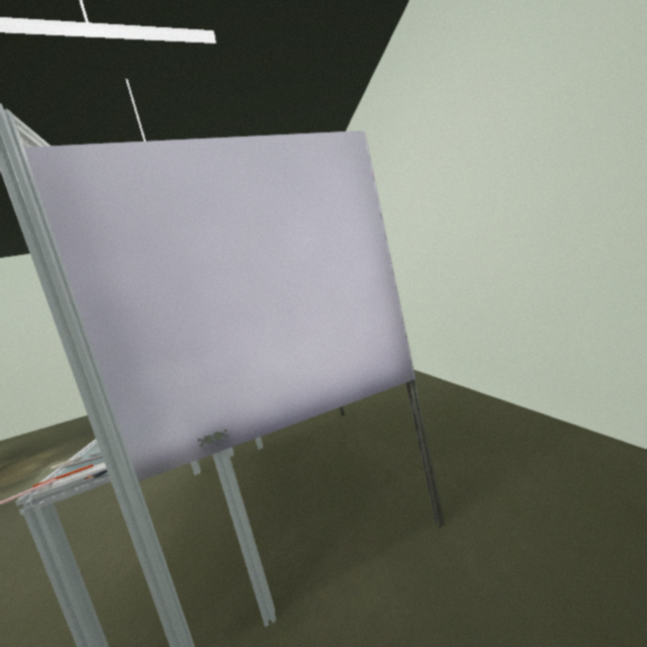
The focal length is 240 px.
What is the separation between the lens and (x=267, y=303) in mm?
819

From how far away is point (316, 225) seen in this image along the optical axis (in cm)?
85.7

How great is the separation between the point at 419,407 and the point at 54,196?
1.394 meters

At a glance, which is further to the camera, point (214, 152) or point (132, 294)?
point (214, 152)

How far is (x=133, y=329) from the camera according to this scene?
715 millimetres

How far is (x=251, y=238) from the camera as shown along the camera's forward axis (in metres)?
0.797

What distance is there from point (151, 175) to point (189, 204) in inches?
4.97

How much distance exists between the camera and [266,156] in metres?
0.802

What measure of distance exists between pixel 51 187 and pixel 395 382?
1.250 metres

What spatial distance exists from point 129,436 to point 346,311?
0.797 metres

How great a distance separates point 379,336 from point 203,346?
2.079 ft

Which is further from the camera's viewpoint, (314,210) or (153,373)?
(314,210)

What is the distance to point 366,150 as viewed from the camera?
2.948 ft

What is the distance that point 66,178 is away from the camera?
660mm

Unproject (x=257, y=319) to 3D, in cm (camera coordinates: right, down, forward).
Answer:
(-22.6, -1.2, 81.1)

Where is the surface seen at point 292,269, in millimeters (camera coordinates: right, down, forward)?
(-109, -191, 838)

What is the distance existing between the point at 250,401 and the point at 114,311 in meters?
0.487

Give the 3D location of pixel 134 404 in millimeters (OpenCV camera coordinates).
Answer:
(-573, 248, 723)

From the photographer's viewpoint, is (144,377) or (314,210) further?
(314,210)

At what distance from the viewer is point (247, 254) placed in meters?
0.796

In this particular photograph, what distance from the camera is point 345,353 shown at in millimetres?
903
